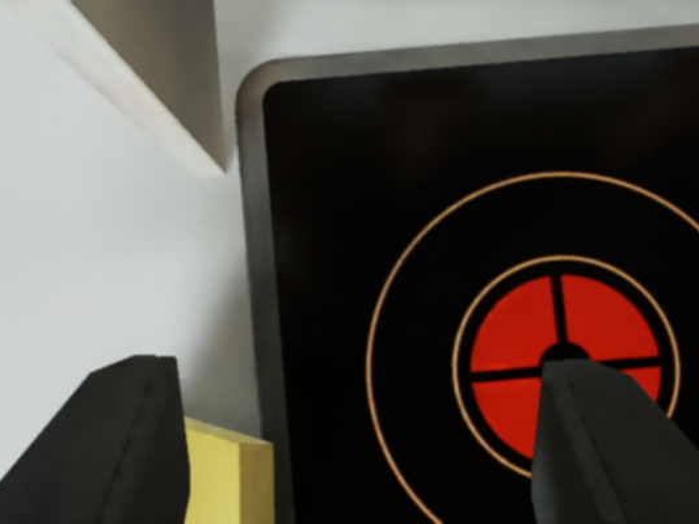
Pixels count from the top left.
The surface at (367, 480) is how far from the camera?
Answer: 234 millimetres
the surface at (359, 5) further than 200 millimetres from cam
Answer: yes
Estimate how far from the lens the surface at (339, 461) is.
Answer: 234 millimetres
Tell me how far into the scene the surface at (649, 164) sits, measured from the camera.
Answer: 241 millimetres
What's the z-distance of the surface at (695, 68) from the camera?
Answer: 243 millimetres
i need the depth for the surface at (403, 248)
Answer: 240 millimetres
